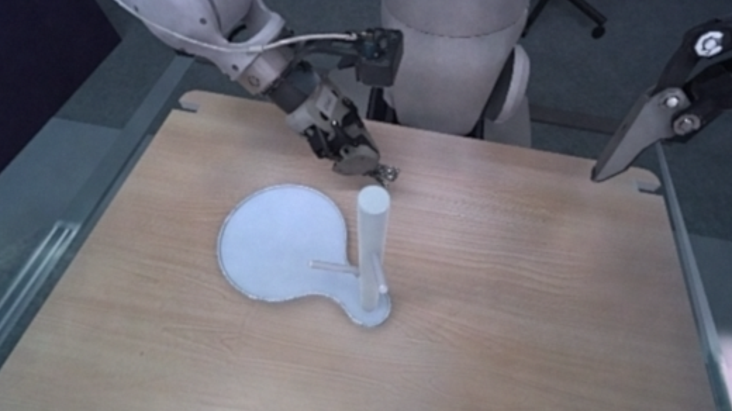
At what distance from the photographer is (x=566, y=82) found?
1.546 metres

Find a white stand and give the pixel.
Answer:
(307,251)

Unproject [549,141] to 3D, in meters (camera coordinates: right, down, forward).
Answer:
(0.732, -0.254, 1.376)

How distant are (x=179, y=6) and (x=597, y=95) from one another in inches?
67.25

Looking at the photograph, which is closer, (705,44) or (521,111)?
(705,44)

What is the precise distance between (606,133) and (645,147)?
150.1 cm

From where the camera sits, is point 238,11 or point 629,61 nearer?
point 238,11

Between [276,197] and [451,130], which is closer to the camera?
[276,197]

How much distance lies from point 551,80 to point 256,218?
1548mm

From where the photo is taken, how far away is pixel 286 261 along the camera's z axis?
1.522 feet

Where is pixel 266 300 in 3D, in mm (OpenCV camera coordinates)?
(-120, 116, 436)

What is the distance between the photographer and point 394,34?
14.44 inches

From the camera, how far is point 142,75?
1.537 meters

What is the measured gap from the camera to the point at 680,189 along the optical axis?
4.155ft

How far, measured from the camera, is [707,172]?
1306mm

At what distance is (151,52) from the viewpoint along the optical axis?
160.8cm

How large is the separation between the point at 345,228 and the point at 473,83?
0.293 meters

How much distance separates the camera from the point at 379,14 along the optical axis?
1.772 metres
